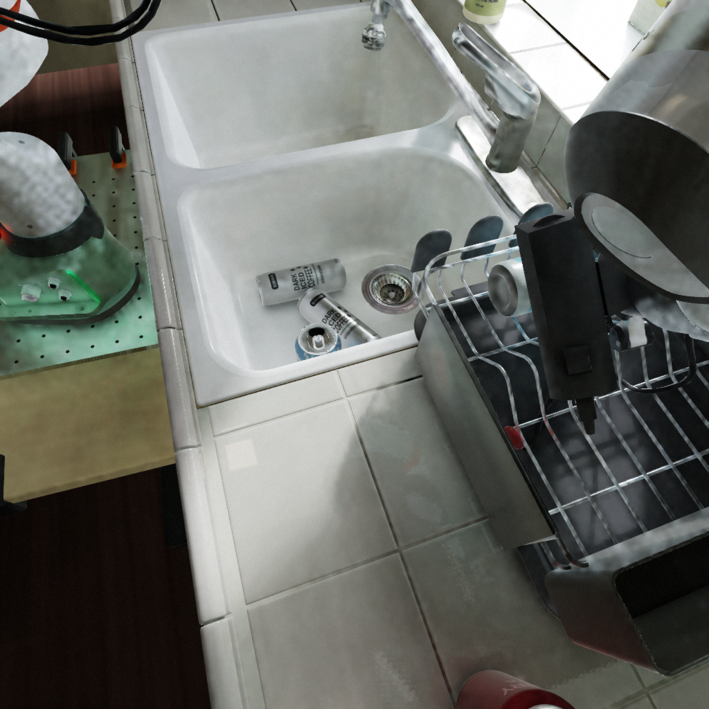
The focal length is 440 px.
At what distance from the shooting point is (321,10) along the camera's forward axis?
0.927m

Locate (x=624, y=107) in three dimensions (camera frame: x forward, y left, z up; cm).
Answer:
(17.0, -10.4, 9.5)

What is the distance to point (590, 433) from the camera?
33.1 cm

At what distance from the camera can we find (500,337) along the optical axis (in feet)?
1.701

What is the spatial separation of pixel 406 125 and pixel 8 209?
771 mm

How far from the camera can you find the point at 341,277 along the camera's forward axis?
0.781 m

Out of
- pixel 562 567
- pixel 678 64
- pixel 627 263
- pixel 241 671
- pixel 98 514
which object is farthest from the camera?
pixel 98 514

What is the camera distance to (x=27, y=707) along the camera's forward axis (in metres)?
1.072

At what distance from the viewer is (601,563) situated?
1.040 feet

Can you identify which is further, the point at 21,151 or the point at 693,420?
the point at 21,151

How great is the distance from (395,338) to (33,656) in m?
1.301

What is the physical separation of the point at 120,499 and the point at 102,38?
1.287 meters

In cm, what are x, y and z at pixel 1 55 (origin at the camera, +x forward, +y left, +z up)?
(44.9, 35.6, 30.2)

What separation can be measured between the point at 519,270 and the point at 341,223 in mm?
422

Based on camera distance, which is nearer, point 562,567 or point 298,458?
point 562,567

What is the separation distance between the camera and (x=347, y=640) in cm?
38.5

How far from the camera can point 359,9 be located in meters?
0.936
